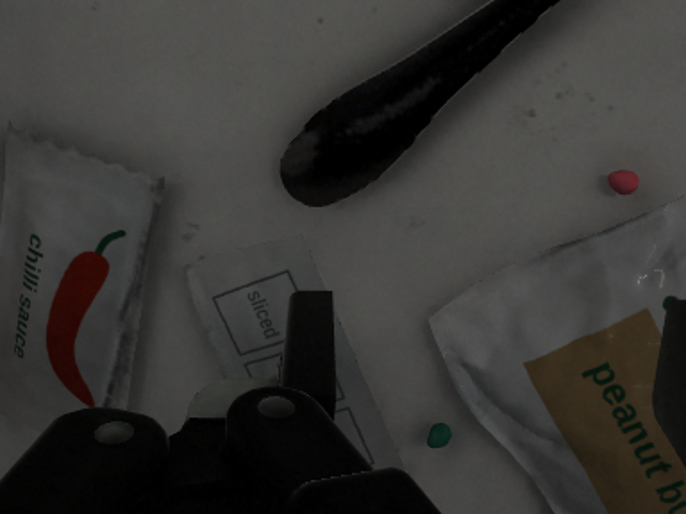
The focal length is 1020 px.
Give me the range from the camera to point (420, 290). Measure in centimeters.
25.5 centimetres

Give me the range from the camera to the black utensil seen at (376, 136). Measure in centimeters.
23.9 centimetres

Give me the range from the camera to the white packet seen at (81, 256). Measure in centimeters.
26.7 centimetres

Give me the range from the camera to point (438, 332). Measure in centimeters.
25.4 centimetres

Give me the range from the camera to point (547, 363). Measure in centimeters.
24.3 centimetres

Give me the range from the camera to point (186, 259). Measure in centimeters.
26.8 centimetres

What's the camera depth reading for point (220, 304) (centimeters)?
26.7 centimetres

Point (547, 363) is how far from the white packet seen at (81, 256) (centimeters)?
12.2 centimetres

